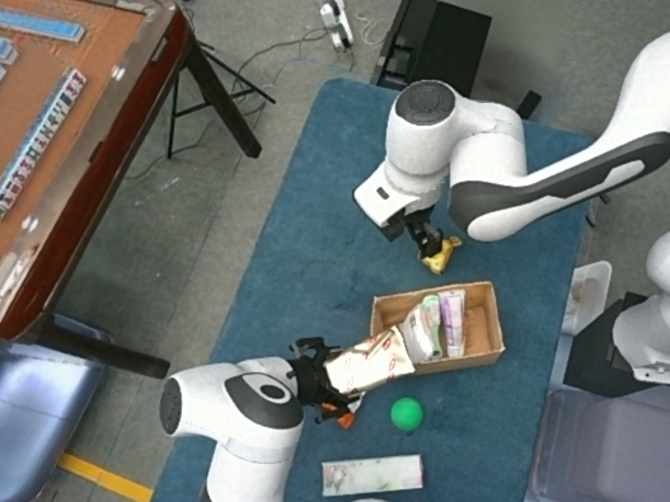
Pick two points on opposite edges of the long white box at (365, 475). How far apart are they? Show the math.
Actual span ~ 19.1 cm
Endpoints: (323, 479), (422, 471)
Span in the image = sqrt((422 - 323)**2 + (479 - 471)**2) = 99 px
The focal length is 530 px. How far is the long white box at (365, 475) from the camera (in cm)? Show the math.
Distance from the camera = focal length * actual span / span in the image = 530 * 19.1 / 99 = 102.3 cm
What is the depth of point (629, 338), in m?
1.058
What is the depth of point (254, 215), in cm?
211.1
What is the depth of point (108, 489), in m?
1.802
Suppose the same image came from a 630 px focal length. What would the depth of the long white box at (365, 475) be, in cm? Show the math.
Distance from the camera = focal length * actual span / span in the image = 630 * 19.1 / 99 = 121.5 cm
